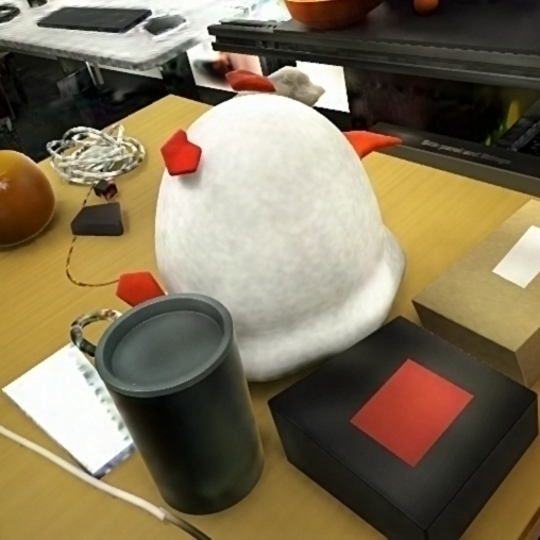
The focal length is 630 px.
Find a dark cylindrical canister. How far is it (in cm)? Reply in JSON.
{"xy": [189, 445], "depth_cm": 35.9}
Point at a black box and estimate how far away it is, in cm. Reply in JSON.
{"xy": [445, 446], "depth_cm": 35.9}
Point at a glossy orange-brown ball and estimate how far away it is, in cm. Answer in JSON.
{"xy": [23, 198], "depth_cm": 68.9}
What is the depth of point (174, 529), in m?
0.399
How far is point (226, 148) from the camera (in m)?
0.384
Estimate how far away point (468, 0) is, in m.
0.925
